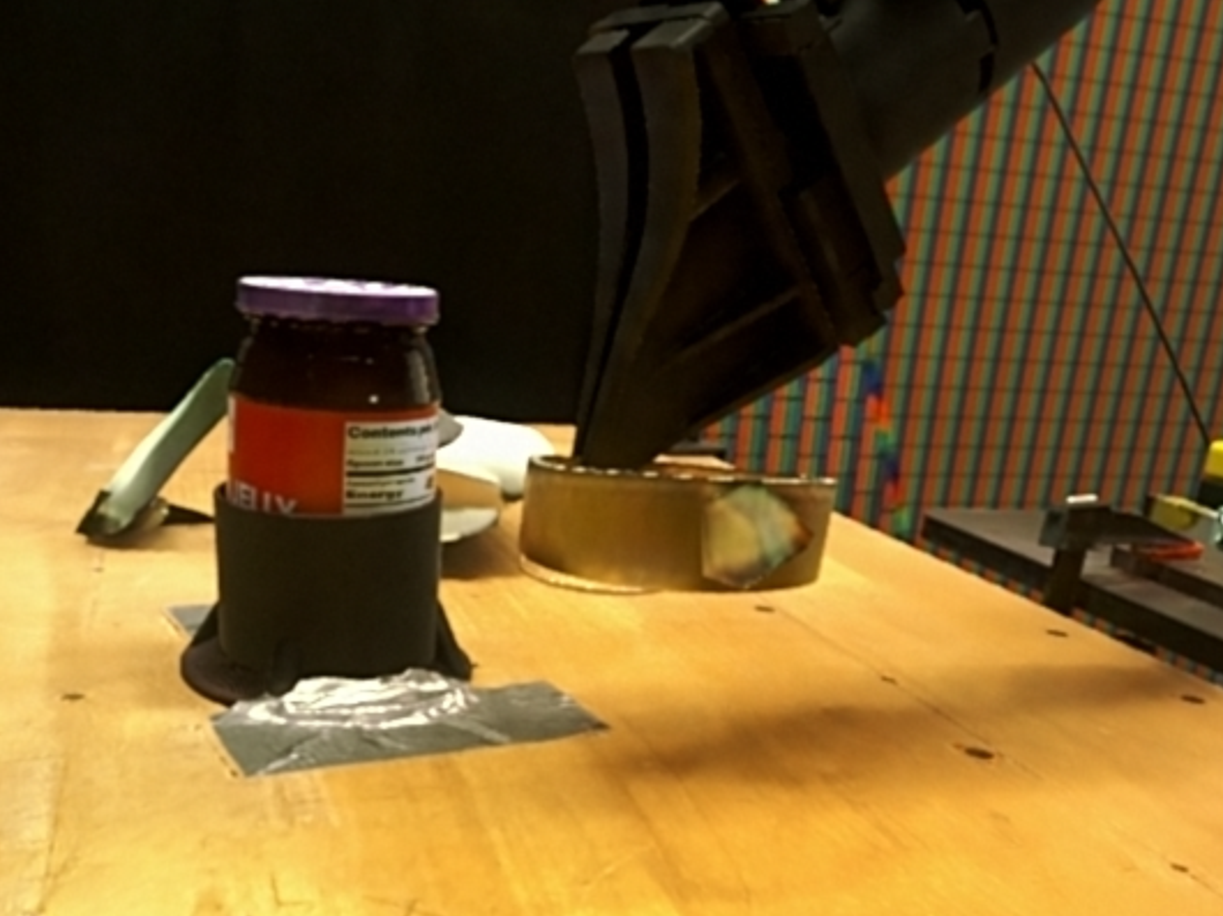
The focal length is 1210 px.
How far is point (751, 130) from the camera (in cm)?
31.1
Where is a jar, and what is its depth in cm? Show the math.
Location: (310, 451)
Endpoints: (228, 411), (438, 421)
Size in the image = √((438 − 228)² + (421 − 411)²) = 210 px
True size ≈ 6.9 cm
Depth = focal length × true size / size in the image = 1210 × 6.9 / 210 = 39.8 cm
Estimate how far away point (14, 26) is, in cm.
91.5
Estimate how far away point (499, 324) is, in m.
1.140
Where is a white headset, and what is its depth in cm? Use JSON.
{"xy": [197, 414], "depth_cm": 57.8}
